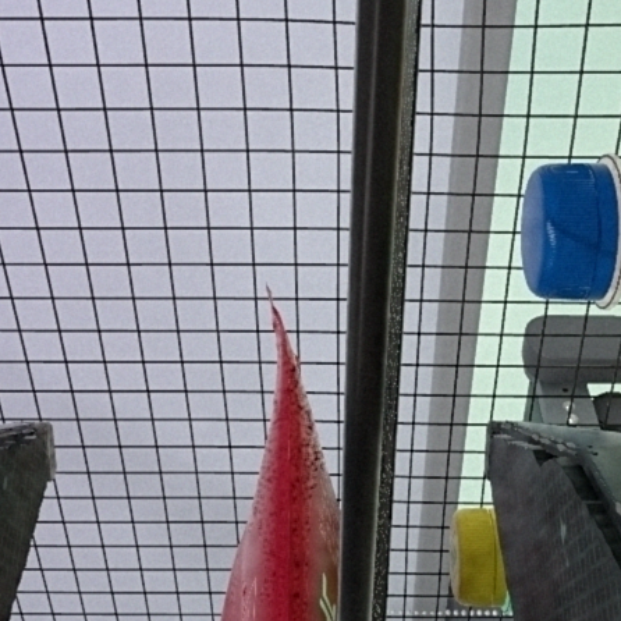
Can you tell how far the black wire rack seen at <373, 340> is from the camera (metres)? Around 0.080 metres.
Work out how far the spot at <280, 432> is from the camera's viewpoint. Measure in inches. Looks like 9.5 inches.
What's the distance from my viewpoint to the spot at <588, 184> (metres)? The depth is 0.195 metres.
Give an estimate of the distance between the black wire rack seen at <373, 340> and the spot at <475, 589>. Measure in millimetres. They're about 236 millimetres apart.
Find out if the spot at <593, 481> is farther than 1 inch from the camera yes
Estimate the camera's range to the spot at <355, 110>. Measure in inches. It's roughly 2.7 inches from the lens.
